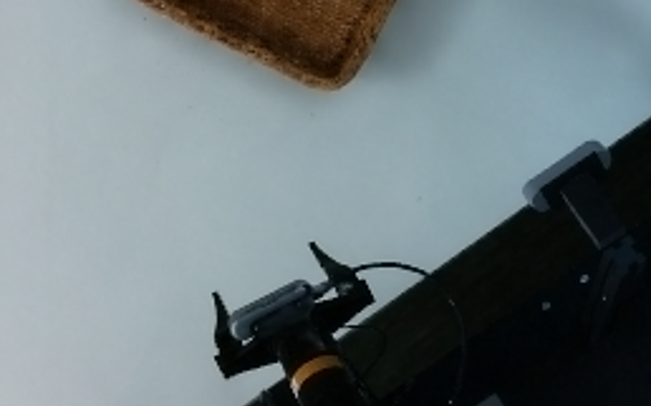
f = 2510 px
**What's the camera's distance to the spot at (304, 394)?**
2.39 m

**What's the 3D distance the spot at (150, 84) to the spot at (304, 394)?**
0.60 m

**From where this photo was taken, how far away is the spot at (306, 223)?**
2.82 m

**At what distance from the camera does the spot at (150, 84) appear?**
2.86 m

